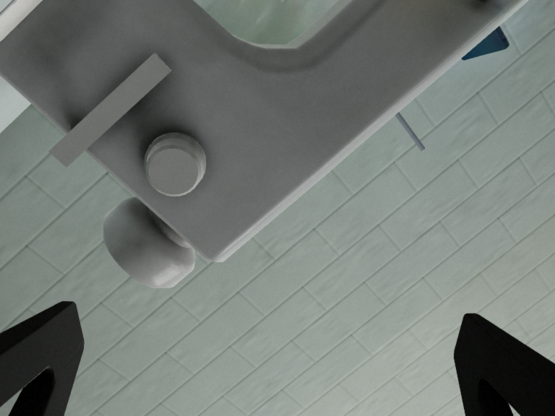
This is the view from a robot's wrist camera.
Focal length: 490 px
measured depth of pixel (245, 285) ... 83.8 centimetres
estimated depth of pixel (290, 263) ... 83.4 centimetres
pixel (129, 375) depth value ... 87.3 centimetres
pixel (469, 128) depth estimate ... 78.5 centimetres
lens-to-pixel (83, 214) distance ... 75.8 centimetres
